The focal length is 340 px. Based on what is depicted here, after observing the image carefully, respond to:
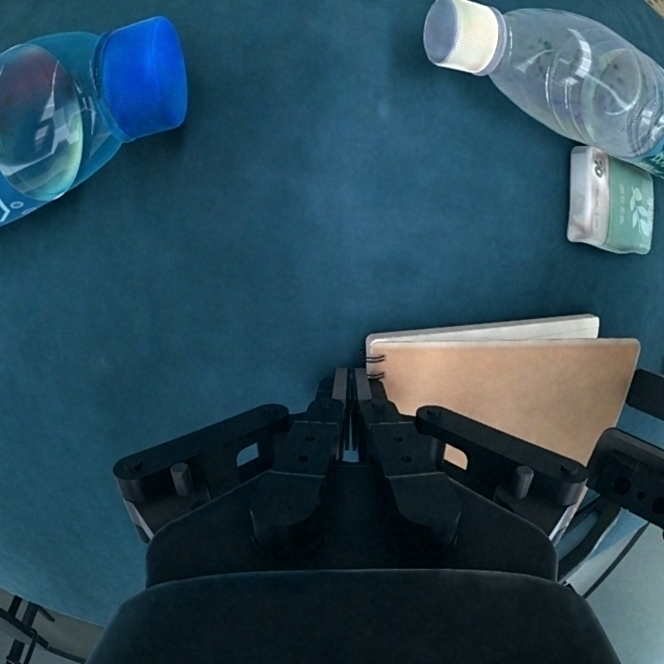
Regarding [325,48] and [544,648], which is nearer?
[544,648]

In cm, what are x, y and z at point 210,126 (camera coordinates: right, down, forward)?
(-5.0, -8.4, 11.5)

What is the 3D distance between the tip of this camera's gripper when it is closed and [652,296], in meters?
0.26

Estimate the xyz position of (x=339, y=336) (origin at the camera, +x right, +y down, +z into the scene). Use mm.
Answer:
(3, 2, 152)

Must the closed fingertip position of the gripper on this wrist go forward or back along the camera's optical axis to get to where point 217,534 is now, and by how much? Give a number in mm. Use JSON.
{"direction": "back", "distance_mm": 95}

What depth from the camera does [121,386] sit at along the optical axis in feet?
0.47

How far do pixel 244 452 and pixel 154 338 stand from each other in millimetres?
74

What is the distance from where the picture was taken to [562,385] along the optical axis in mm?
137

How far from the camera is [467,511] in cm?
6.0

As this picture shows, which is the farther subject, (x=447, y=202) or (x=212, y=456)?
(x=447, y=202)

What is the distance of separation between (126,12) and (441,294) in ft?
0.69

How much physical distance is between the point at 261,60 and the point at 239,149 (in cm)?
4.2

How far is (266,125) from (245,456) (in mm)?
158

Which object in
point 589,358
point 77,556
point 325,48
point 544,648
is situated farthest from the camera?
point 77,556

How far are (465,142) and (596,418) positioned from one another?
15.8 cm

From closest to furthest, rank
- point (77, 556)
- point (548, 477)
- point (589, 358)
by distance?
point (548, 477) → point (589, 358) → point (77, 556)

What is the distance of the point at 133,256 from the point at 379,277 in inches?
4.30

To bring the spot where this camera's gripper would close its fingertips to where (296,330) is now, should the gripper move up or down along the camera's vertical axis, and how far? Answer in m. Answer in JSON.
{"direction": "up", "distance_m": 0.028}

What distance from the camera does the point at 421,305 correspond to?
153 millimetres

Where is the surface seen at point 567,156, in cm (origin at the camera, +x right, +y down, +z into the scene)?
(13.2, -9.8, 13.8)

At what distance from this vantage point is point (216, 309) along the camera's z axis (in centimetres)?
14.0

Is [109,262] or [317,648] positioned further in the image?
[109,262]

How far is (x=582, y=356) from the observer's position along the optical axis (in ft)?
0.43

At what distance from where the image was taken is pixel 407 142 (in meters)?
0.13

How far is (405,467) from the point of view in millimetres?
69

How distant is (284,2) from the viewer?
0.10 meters

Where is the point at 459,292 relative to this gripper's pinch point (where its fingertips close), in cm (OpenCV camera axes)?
(5.3, -4.7, 0.4)
